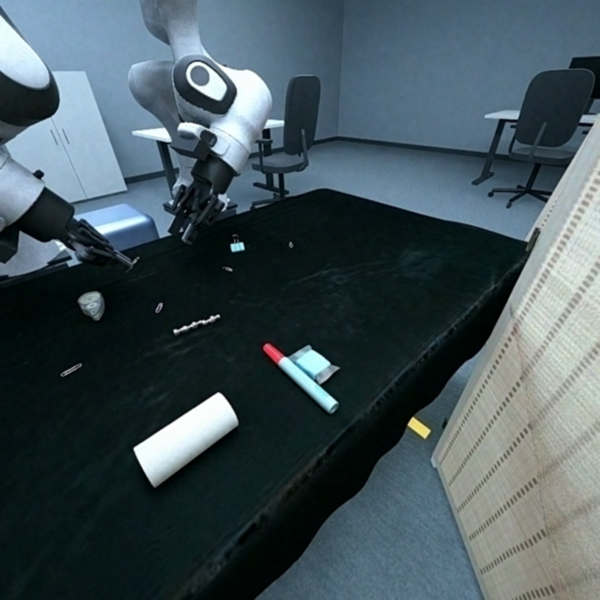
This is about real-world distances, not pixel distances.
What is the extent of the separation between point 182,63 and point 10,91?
274 millimetres

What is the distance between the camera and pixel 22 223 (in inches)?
16.56

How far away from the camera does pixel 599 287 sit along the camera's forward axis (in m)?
0.433

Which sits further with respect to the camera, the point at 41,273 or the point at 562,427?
the point at 41,273

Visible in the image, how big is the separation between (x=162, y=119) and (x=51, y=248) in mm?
438

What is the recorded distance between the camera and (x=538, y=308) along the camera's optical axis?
54.2 centimetres

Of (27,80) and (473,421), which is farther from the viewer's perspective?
(473,421)

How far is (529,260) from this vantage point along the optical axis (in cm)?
55.5

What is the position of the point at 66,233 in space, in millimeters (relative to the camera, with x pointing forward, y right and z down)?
(454, -360, -103)

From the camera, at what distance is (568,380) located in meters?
0.491

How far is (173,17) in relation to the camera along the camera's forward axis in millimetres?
572

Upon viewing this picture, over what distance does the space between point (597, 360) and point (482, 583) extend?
2.264 ft

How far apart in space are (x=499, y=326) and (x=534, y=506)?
1.152 ft

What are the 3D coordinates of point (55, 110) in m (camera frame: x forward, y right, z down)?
(0.396, -0.328, -0.254)

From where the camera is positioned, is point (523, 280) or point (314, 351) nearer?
point (314, 351)

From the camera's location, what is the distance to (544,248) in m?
0.521

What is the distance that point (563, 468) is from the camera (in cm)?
50.6

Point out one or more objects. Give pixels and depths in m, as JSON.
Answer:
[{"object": "white correction tape dispenser", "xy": [92, 305], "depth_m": 0.547}, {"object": "wrapped eraser", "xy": [311, 369], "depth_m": 0.418}, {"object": "white roll", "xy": [205, 416], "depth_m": 0.326}]
